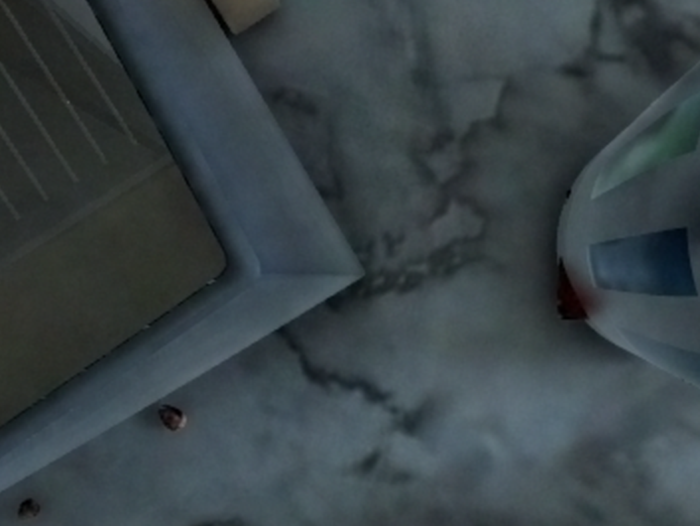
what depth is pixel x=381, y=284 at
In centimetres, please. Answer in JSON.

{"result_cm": 15.7}

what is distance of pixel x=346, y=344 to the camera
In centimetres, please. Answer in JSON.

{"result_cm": 15.7}

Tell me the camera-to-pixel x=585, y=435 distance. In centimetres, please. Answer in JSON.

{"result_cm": 15.0}

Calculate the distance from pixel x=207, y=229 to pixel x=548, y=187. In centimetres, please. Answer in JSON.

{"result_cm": 9.8}

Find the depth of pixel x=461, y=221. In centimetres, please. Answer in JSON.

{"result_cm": 15.5}

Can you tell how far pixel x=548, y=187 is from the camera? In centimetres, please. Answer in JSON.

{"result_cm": 15.4}

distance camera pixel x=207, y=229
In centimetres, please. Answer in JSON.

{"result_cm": 15.9}

